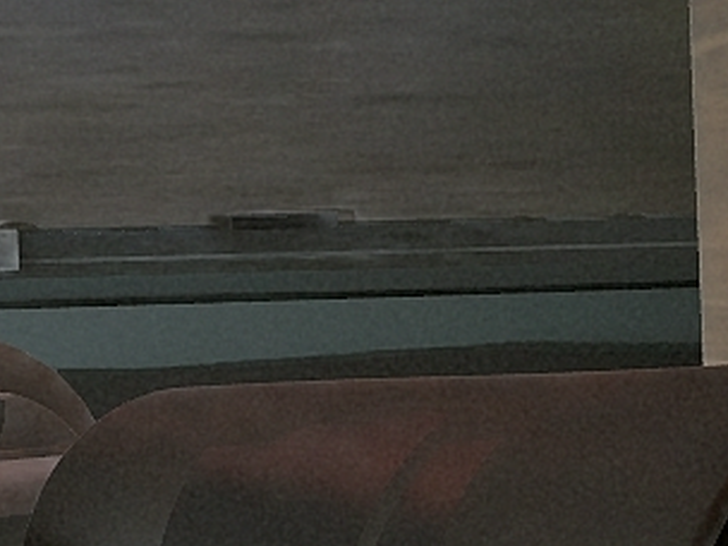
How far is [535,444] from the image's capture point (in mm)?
253

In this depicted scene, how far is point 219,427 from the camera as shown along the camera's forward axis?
0.320 meters

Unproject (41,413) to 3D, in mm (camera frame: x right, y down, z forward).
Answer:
(-74, 32, 448)

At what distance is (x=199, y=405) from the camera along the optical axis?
1.103 ft

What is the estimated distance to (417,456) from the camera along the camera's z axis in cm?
27.0

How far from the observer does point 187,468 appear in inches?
12.39

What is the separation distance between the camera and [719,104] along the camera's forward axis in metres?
1.061

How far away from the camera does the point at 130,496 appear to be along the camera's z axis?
0.323m

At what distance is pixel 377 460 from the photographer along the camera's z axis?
0.905ft

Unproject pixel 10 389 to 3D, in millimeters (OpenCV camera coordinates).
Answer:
(-83, 27, 461)

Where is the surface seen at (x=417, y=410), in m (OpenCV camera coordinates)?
(0.008, 0.020, 0.284)

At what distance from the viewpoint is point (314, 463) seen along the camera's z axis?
0.287 metres
